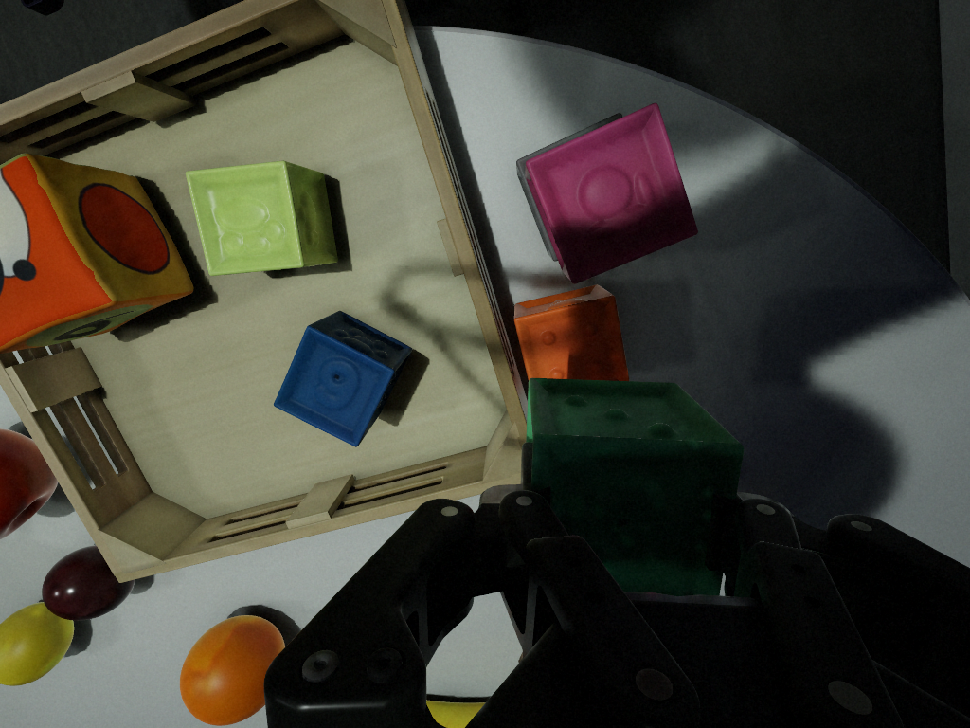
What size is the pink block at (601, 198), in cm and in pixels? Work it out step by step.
Actual span ≈ 5.5 cm
Opposite edges: (543, 222), (678, 167)
Apparent span = √((678 - 543)² + (222 - 167)²) = 146 px
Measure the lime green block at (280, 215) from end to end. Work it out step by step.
Actual span ≈ 7.3 cm
Opposite edges: (197, 224), (329, 210)
Apparent span = √((329 - 197)² + (224 - 210)²) = 133 px
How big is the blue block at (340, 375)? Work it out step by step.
Actual span ≈ 7.4 cm
Opposite edges: (315, 426), (366, 324)
Apparent span = √((366 - 315)² + (426 - 324)²) = 114 px
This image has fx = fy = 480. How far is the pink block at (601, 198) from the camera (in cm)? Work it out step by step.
Depth = focal length · actual span / apparent span = 480 · 5.5 / 146 = 18.1 cm
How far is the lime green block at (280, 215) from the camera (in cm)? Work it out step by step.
Depth = focal length · actual span / apparent span = 480 · 7.3 / 133 = 26.3 cm
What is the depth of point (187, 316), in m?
0.32
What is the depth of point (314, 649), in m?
0.07
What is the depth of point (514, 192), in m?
0.29
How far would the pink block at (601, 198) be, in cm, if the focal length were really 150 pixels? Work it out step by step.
Depth = focal length · actual span / apparent span = 150 · 5.5 / 146 = 5.7 cm
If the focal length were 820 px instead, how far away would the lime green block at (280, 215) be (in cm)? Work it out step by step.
Depth = focal length · actual span / apparent span = 820 · 7.3 / 133 = 45.0 cm
